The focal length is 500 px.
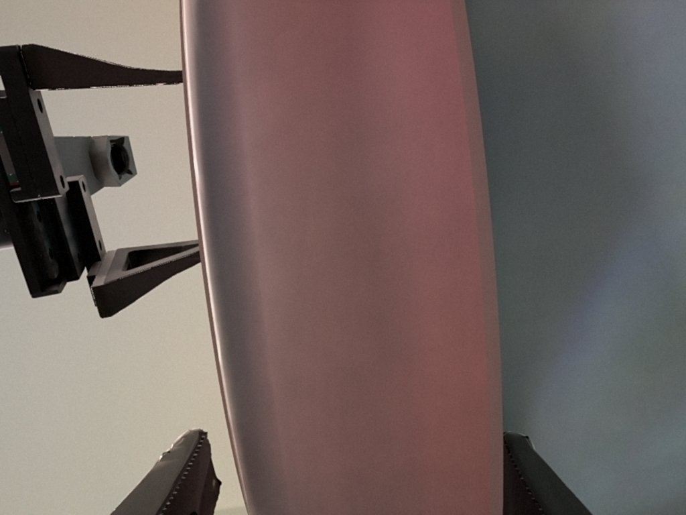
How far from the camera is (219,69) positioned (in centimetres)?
6.2

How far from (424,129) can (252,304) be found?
0.029m

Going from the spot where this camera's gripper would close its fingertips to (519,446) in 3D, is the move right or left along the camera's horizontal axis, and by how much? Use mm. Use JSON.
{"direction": "right", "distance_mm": 30}

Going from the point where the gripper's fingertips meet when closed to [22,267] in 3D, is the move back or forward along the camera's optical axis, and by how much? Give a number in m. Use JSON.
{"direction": "forward", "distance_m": 0.145}

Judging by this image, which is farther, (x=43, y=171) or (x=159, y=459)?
(x=43, y=171)

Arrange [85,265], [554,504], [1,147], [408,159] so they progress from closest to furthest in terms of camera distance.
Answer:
1. [408,159]
2. [554,504]
3. [1,147]
4. [85,265]

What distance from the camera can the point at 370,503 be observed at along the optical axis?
0.057 metres

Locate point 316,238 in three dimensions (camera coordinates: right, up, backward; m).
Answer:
(-0.003, 0.002, -0.053)

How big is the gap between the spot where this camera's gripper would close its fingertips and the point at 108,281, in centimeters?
20.7

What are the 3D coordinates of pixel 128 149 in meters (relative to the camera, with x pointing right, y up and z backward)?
(-0.153, 0.077, -0.357)

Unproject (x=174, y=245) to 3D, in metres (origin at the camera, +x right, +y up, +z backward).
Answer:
(-0.103, 0.007, -0.307)

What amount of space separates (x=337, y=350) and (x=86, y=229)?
0.281m

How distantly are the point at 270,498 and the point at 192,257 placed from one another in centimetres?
23.3

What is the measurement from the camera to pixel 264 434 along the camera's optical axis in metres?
0.065

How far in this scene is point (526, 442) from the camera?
3.66 inches

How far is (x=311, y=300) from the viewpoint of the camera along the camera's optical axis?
55mm

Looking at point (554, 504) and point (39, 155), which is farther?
point (39, 155)

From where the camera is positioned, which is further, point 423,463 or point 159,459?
point 159,459

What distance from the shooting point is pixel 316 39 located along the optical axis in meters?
0.052

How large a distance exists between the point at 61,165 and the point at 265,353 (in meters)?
0.240

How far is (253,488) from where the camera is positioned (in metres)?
0.073

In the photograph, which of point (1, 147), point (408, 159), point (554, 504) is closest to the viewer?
point (408, 159)

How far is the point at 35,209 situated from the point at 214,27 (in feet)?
0.752

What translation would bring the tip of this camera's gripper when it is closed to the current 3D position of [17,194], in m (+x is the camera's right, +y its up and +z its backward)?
(-0.154, 0.069, -0.133)

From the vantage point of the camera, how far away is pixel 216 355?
3.09 inches

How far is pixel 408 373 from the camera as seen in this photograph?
51 millimetres
